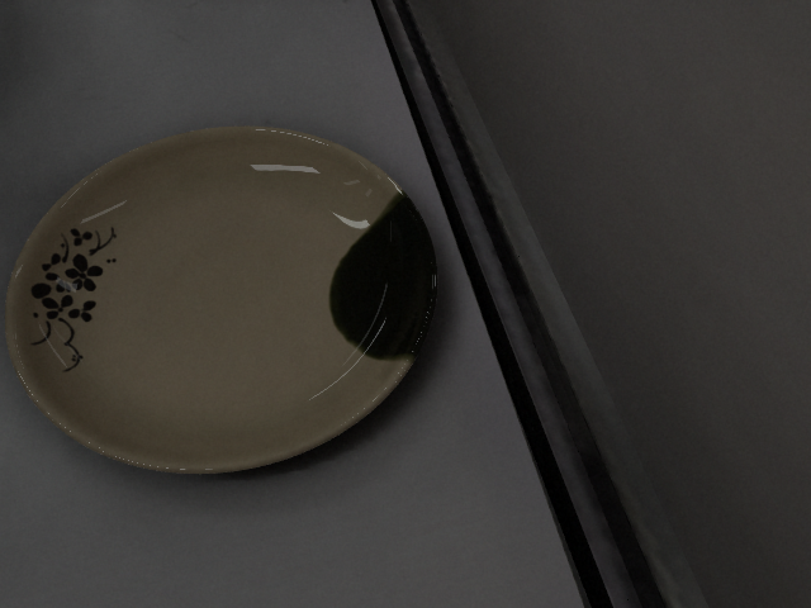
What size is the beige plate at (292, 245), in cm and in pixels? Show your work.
Real span ≈ 14.9 cm
Edge pixels: (8, 352), (433, 246)
Span in the image = √((433 - 8)² + (352 - 246)²) = 438 px
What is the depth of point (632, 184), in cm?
25.8
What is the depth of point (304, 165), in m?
0.30
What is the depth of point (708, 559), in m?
0.25
